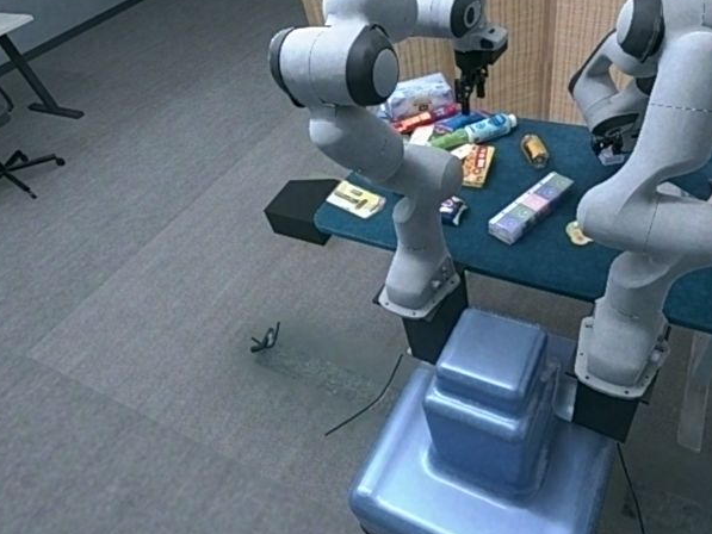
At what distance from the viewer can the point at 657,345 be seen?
96.8 centimetres

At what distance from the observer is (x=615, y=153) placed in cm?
123.6

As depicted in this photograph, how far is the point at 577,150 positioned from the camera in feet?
4.993

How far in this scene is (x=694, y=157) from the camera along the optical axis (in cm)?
71.6

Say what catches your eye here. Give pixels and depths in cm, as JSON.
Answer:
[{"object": "yellow blister pack", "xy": [361, 204], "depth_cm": 156.1}, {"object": "long box", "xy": [546, 198], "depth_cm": 134.7}]

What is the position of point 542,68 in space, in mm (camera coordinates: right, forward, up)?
(939, 2419, 986)

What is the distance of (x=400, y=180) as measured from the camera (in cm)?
104.5

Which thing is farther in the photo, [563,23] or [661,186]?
[563,23]

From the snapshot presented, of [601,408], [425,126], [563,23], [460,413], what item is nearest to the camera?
[460,413]

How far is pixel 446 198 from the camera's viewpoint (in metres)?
1.028

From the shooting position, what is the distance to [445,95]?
1790 millimetres

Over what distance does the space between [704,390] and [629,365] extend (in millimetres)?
971

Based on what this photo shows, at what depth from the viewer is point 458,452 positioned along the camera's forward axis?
3.962 feet

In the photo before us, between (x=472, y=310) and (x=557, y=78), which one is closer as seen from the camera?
(x=472, y=310)

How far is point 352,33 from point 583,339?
0.774 metres

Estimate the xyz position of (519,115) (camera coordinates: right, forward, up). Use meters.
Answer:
(0.878, 2.582, 0.801)

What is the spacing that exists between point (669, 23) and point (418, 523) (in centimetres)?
118.1

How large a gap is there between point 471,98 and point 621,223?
1853 mm
